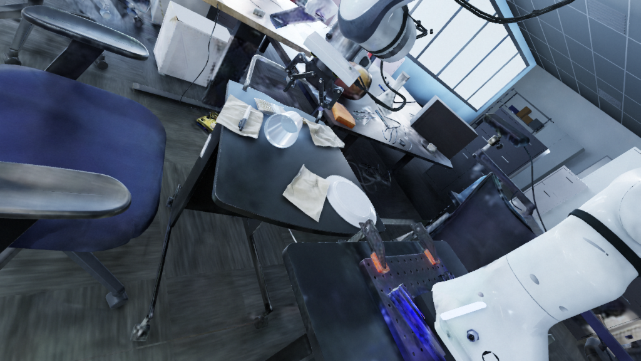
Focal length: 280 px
closer one (the point at (485, 351), the clear plastic cup located at (287, 124)):
point at (485, 351)
line length the beige napkin located at (304, 192) to the clear plastic cup located at (287, 124) (mm):
251
range to the office chair located at (57, 166) (mm):
630
the white plate located at (350, 210) depth from viewpoint (mm):
758
